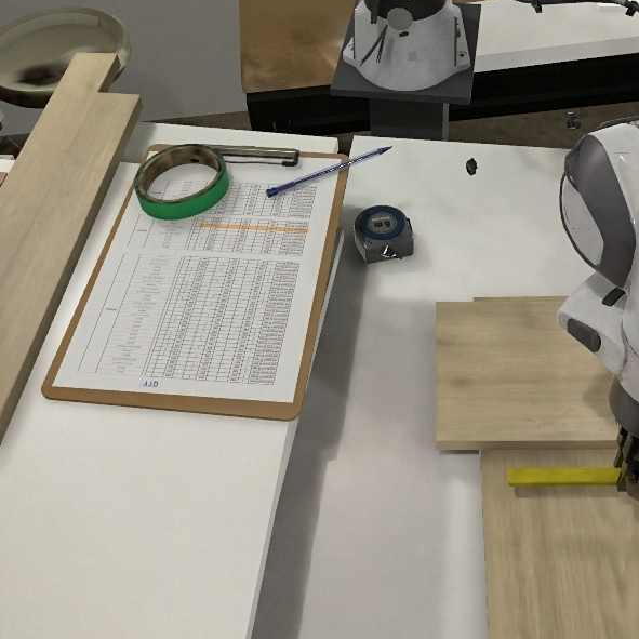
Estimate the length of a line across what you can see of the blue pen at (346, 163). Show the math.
True size ≈ 14.6 cm
Edge pixels: (266, 194), (392, 147)
Apparent size = √((392 − 266)² + (194 − 147)²) = 134 px
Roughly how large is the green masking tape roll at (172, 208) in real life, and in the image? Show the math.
True size ≈ 9.2 cm
Edge pixels: (137, 196), (225, 166)
Apparent size = √((225 − 137)² + (196 − 166)²) = 93 px
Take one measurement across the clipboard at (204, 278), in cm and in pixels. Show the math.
True size ≈ 22.8 cm
Edge pixels: (98, 257), (323, 302)
Apparent size = √((323 − 98)² + (302 − 257)²) = 229 px
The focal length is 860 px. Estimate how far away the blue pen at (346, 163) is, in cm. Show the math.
Depth = focal length × true size ÷ apparent size = 860 × 14.6 ÷ 134 = 93.7 cm
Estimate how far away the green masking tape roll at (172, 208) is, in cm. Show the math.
Depth = focal length × true size ÷ apparent size = 860 × 9.2 ÷ 93 = 85.1 cm
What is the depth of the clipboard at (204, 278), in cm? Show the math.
Depth = focal length × true size ÷ apparent size = 860 × 22.8 ÷ 229 = 85.6 cm
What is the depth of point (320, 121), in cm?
230.8
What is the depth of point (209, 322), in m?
0.781
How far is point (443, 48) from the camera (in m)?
1.203
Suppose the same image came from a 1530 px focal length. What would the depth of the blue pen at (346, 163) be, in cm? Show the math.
Depth = focal length × true size ÷ apparent size = 1530 × 14.6 ÷ 134 = 166.7 cm
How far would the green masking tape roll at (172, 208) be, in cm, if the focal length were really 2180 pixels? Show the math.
Depth = focal length × true size ÷ apparent size = 2180 × 9.2 ÷ 93 = 215.7 cm
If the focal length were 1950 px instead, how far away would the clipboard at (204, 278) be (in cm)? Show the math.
Depth = focal length × true size ÷ apparent size = 1950 × 22.8 ÷ 229 = 194.1 cm
